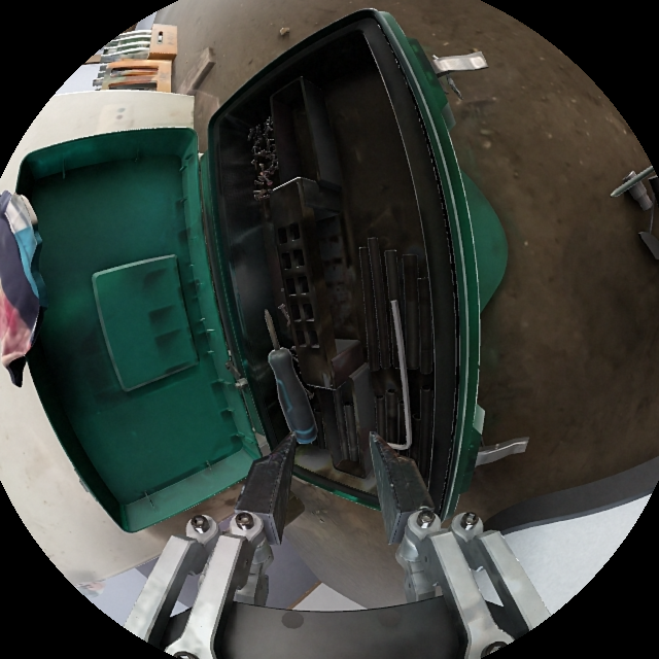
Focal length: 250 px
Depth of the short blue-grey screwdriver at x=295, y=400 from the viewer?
24.9 centimeters

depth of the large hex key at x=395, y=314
17.5 centimeters

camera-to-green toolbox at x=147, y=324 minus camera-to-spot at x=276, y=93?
6.6 centimeters

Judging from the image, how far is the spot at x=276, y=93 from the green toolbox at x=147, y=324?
27.3 centimeters

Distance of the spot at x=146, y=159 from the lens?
19.7 centimeters

